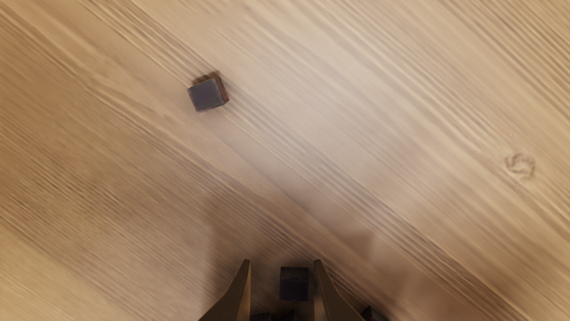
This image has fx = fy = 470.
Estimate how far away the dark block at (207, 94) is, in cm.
18.8
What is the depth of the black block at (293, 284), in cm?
19.9
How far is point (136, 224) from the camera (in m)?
0.203
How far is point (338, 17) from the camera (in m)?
0.177
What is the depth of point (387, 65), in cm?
18.1
